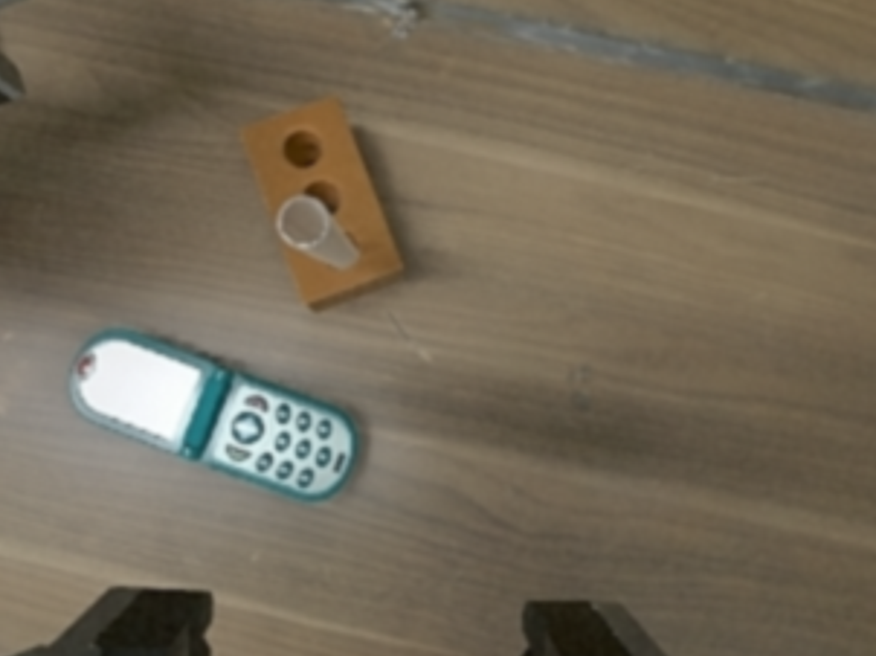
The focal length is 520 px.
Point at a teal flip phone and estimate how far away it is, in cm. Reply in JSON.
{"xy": [288, 428], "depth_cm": 27.3}
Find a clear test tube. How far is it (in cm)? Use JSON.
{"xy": [329, 227], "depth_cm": 14.9}
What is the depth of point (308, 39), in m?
0.313
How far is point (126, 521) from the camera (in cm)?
28.4
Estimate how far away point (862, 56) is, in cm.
32.3
